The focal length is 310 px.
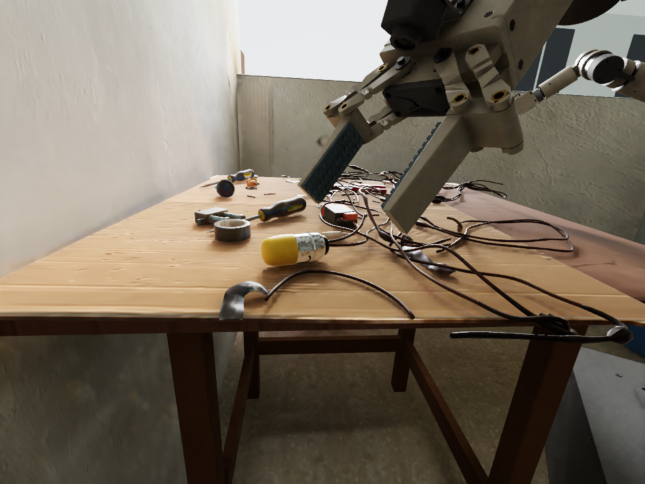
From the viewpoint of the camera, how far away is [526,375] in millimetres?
455

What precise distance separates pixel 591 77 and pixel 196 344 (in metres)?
1.00

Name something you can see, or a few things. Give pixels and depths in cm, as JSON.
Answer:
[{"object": "brown wire", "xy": [372, 285], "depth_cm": 26.4}, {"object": "long dark wire", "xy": [494, 287], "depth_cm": 23.9}, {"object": "black tape scrap", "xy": [233, 311], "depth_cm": 21.8}, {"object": "black tape roll", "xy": [241, 230], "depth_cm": 36.0}]

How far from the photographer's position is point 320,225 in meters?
0.44

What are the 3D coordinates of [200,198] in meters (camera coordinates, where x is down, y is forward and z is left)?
(-0.082, 0.588, 0.229)

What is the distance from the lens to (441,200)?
2.082 ft

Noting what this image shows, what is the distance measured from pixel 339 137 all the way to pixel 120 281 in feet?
0.70

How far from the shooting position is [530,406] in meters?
0.45

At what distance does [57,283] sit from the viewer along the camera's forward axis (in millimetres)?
252

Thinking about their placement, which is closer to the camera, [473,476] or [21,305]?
[21,305]

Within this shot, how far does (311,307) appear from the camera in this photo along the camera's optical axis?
0.23 metres

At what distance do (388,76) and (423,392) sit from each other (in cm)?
83.9

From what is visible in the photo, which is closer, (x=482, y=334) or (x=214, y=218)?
(x=482, y=334)

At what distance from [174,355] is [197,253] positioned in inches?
5.18

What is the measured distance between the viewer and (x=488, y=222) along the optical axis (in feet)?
1.60

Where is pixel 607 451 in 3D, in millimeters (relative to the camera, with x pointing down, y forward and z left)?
(355, 532, -483)

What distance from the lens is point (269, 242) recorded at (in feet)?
0.93

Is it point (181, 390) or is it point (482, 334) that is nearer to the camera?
point (482, 334)
